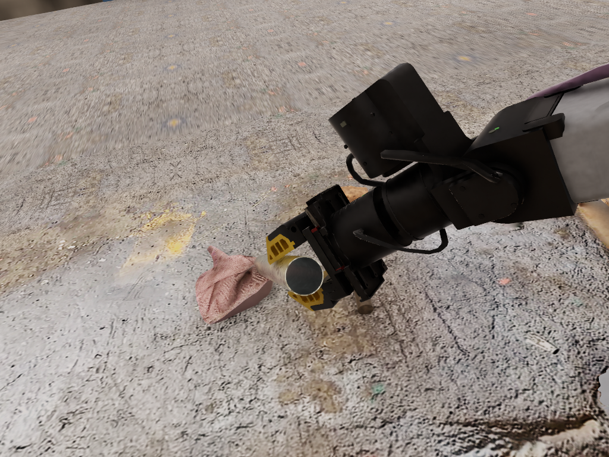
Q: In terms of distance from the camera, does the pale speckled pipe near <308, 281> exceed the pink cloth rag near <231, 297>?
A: no
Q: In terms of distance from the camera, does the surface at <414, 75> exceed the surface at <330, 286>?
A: no
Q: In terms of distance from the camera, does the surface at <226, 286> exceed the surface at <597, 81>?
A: yes
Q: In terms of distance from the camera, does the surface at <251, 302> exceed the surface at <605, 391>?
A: yes
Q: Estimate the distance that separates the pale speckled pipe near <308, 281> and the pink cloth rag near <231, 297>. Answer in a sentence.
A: The actual distance between the pale speckled pipe near <308, 281> and the pink cloth rag near <231, 297> is close to 10.7 in.
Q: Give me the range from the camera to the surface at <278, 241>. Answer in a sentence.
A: Along the camera's viewing axis, the surface at <278, 241> is 15.7 in out.
